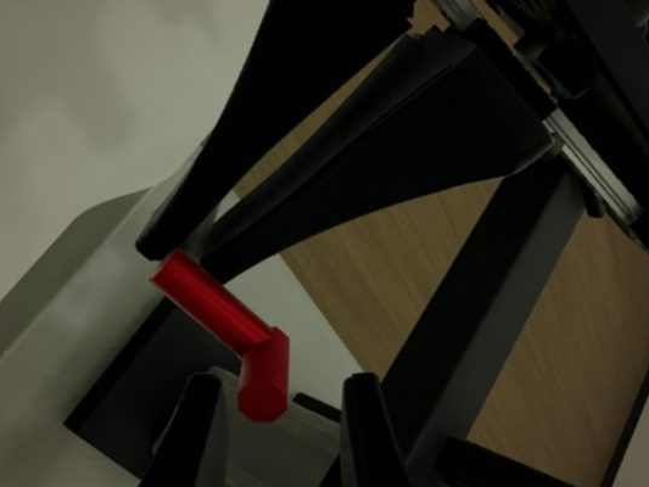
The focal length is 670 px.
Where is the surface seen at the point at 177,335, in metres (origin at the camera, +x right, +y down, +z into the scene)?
(-0.166, 0.104, 0.747)

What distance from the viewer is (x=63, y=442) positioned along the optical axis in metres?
0.70

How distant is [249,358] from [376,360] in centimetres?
175.2

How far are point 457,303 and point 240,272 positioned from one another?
34.5 centimetres

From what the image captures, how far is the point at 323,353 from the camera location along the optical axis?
3.281 ft

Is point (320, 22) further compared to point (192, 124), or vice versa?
point (192, 124)

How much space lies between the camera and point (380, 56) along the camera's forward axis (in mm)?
1620

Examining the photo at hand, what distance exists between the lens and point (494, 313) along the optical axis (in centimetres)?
45.3

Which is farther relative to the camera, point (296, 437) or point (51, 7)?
point (296, 437)

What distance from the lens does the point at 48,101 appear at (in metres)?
0.29

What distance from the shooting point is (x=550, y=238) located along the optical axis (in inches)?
19.73

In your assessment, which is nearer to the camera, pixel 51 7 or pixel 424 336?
pixel 51 7

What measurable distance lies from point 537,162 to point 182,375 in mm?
463

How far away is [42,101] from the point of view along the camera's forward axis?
0.29m

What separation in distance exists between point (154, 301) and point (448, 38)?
0.68 metres

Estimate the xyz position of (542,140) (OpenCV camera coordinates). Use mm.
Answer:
(36, -17, 111)

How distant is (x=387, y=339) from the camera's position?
1.87 metres
